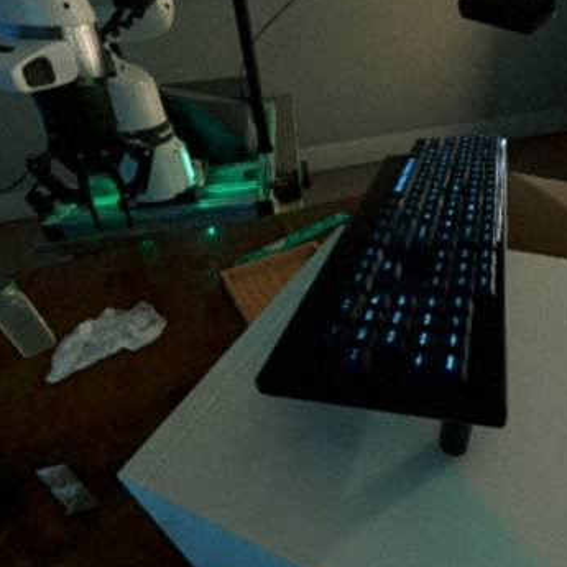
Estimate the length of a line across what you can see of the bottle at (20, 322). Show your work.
Real span ≈ 8.7 cm
Edge pixels: (4, 300), (41, 351)
Span in the image = √((41 − 4)² + (351 − 300)²) = 63 px
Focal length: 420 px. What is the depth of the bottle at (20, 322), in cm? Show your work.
Distance from the camera = focal length × real span ÷ span in the image = 420 × 8.7 ÷ 63 = 58.0 cm
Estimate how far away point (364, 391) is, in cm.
21.2
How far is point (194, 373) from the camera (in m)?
0.55
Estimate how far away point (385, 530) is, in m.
0.22
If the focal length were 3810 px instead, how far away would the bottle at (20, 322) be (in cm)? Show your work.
Distance from the camera = focal length × real span ÷ span in the image = 3810 × 8.7 ÷ 63 = 526.1 cm
